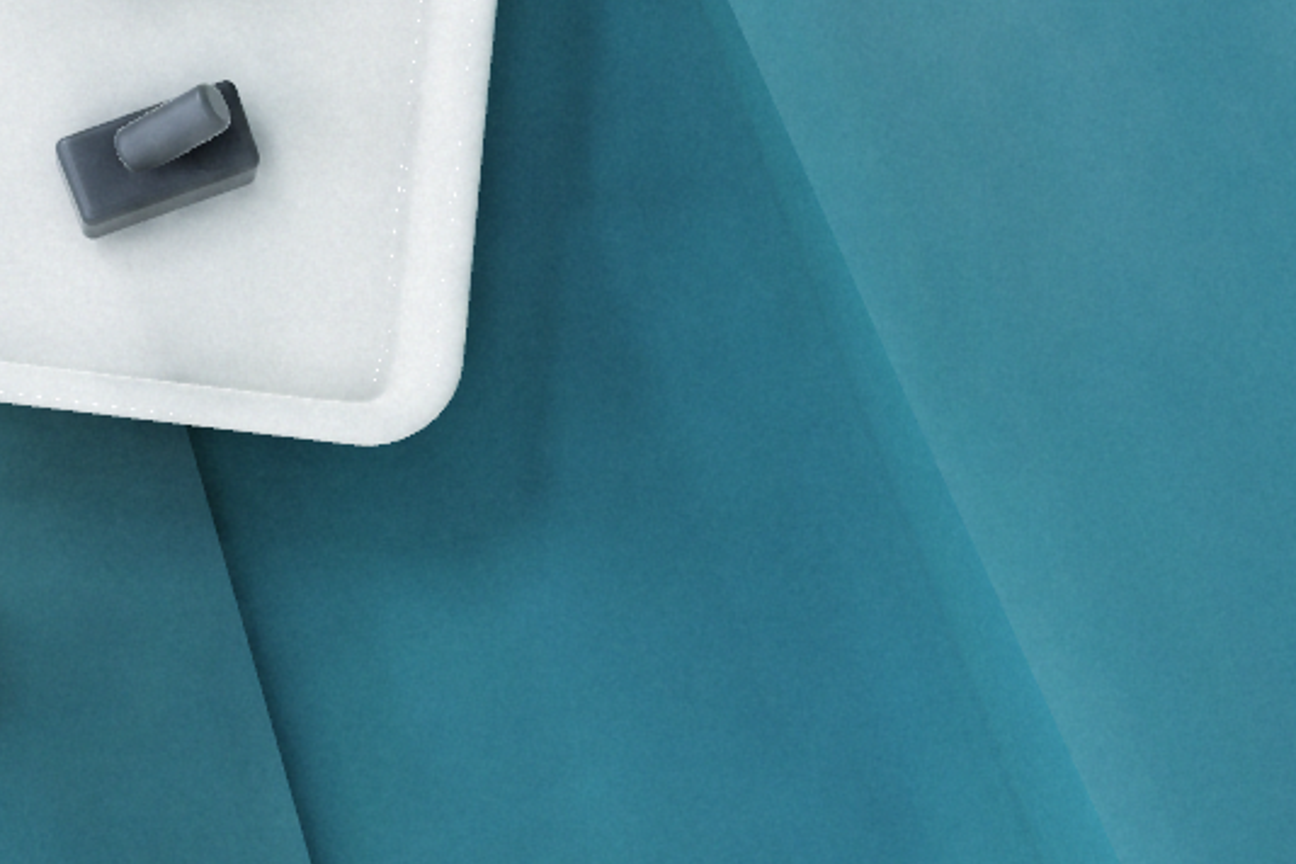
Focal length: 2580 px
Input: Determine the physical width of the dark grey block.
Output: About 36 mm.
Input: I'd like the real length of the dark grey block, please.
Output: About 66 mm.
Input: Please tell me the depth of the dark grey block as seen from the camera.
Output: About 863 mm.
